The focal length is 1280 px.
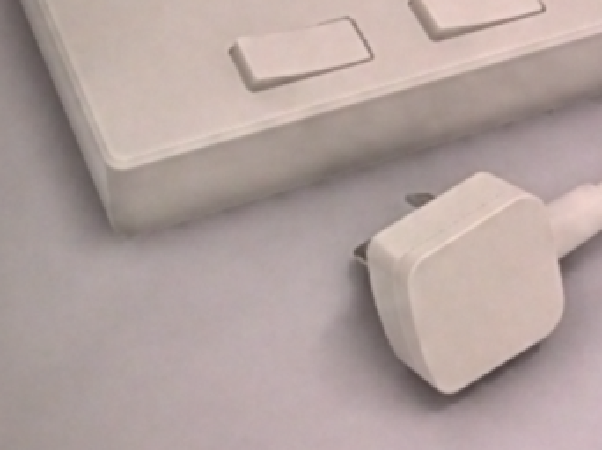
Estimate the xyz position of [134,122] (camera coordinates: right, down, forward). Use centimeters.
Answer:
(-3.5, -2.1, 27.2)

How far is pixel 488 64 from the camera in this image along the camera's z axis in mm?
287

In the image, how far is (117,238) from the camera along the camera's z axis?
0.937ft

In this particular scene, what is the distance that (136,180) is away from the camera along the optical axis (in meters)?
0.27

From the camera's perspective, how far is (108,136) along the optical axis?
270mm

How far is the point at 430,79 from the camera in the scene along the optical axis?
283 mm

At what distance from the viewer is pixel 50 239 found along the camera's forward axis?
0.28 m

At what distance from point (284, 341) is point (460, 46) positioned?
78 millimetres

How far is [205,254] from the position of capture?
0.931 ft

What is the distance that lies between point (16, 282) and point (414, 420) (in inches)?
3.54

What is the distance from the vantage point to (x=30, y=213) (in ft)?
0.95

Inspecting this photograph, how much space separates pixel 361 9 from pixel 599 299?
85 mm

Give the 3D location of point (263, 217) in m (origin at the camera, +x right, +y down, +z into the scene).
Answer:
(-0.008, -0.002, 0.290)

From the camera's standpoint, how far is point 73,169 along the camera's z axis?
29.6cm

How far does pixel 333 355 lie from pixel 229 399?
0.02 metres

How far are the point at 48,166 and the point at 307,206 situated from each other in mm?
60

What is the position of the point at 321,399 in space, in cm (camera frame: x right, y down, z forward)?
(0.4, 3.6, 26.3)

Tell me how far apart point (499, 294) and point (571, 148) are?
0.213 feet
